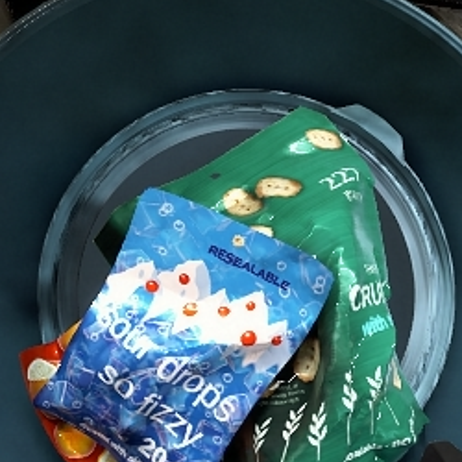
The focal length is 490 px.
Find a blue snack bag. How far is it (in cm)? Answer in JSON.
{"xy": [174, 353], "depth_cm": 18.4}
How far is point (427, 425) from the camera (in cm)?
22.4
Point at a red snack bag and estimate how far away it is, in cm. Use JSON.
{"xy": [65, 440], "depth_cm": 20.9}
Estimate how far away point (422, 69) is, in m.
0.212
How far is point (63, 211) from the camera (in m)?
0.260
